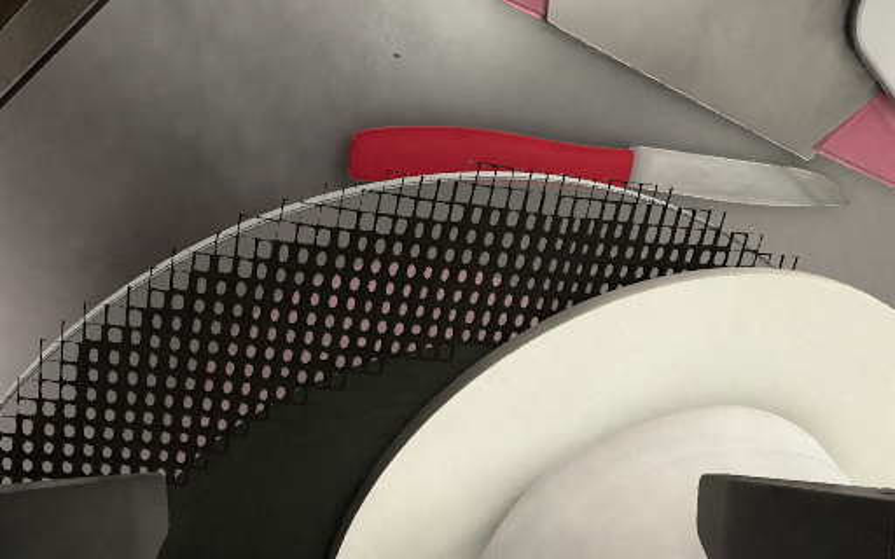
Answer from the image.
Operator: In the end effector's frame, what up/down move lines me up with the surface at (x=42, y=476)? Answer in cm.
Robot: down: 2.0
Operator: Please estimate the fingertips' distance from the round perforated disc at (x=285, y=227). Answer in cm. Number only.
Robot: 7.6
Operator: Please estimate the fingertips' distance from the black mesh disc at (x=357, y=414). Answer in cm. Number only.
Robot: 7.4
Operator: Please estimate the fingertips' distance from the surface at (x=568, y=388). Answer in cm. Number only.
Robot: 8.5
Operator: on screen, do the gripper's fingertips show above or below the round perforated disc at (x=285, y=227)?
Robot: below
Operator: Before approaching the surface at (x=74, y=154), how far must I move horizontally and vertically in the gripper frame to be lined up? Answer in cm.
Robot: left: 11.3 and up: 5.1
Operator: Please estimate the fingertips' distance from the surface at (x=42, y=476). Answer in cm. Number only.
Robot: 10.9
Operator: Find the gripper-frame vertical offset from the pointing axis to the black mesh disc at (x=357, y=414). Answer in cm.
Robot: down: 1.1
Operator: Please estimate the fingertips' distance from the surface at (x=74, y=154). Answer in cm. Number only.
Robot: 18.3
